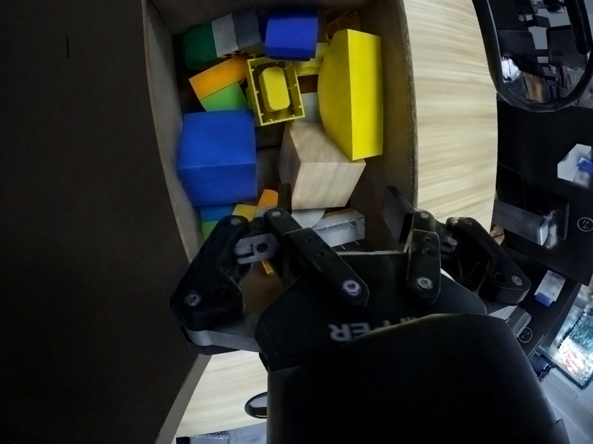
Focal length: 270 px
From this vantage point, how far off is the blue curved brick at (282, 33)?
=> 5.3 inches.
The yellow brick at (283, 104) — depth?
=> 6.6 inches.
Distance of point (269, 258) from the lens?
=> 5.0 inches.
